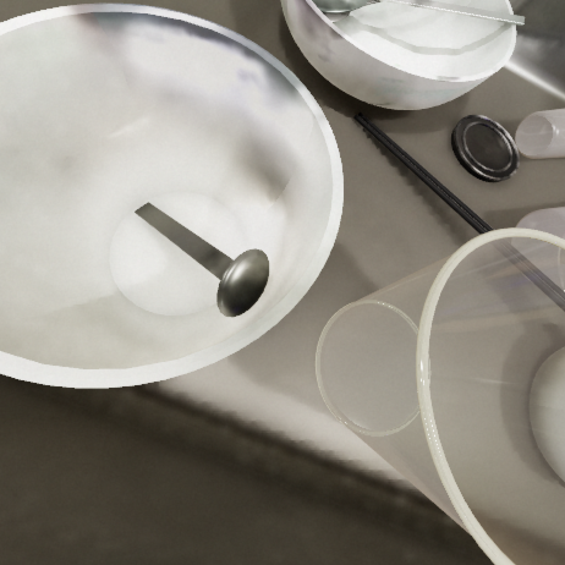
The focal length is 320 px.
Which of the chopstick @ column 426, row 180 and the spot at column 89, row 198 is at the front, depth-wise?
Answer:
the spot at column 89, row 198
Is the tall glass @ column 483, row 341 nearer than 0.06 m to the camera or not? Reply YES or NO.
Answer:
NO
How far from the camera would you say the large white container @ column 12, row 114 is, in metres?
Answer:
roughly 0.101 m
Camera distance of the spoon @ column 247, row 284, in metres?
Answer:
roughly 0.115 m
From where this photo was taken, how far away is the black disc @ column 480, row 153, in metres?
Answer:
roughly 0.227 m
